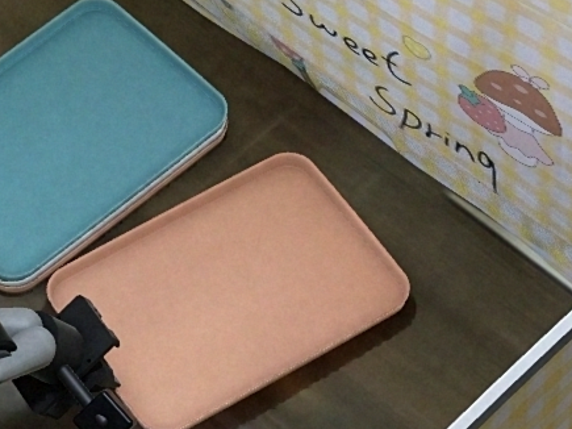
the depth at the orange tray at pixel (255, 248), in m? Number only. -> 3.00
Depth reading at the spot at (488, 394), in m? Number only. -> 2.17
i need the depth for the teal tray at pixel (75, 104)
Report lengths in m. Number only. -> 3.11
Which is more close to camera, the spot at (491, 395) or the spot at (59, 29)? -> spot at (491, 395)
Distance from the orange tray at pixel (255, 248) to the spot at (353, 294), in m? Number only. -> 0.11
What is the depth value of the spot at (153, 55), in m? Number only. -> 3.14
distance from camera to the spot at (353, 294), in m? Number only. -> 2.97
